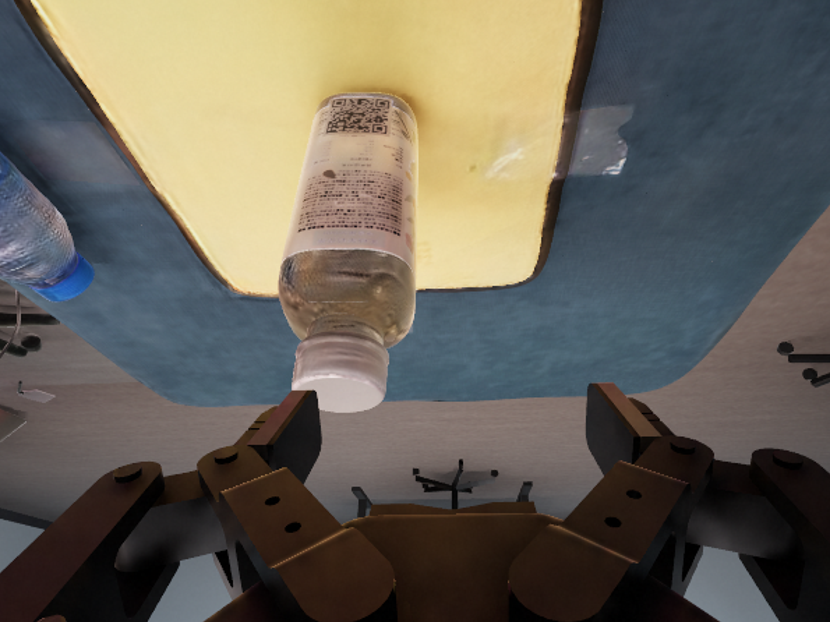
**Does the pale yellow drink bottle at (x=353, y=135) lie closer than 110 millimeters to the tips of the claw?
1) No 2) Yes**
1

**how far left-right is point (x=455, y=88) relative to the hand**
Right 2 millimeters

**How far is point (x=0, y=122) from where the picture was taken?
1) 185 millimeters 2) 288 millimeters**
2

